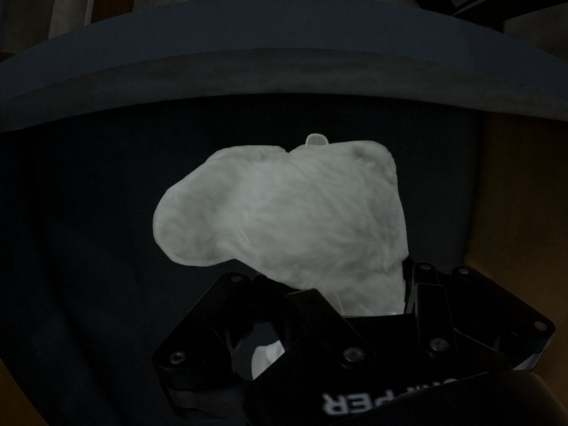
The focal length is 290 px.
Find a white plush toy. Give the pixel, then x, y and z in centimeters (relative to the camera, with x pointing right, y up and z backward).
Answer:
[273, 204], at (-0.4, 0.3, -10.1)

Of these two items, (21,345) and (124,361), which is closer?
(21,345)

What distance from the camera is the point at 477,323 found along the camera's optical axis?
0.323 ft

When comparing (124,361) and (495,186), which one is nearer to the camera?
(495,186)

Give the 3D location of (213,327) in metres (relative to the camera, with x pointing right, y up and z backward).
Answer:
(-0.023, -0.037, -0.087)

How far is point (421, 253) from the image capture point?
214 mm

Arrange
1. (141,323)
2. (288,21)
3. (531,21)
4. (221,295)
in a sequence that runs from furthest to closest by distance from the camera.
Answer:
(531,21)
(141,323)
(221,295)
(288,21)

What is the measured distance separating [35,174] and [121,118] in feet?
0.357

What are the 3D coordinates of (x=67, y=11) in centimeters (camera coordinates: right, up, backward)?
(-57.4, 53.4, -47.2)

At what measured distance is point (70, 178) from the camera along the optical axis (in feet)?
0.621

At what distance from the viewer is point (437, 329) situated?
7.3 centimetres

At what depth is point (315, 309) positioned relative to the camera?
0.287ft

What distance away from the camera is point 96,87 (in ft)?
0.223

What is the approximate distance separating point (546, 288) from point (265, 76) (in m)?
0.194

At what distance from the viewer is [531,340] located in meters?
0.065

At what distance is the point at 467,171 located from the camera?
195mm

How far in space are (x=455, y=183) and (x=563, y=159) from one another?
9.5 centimetres

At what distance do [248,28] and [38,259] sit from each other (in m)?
0.282
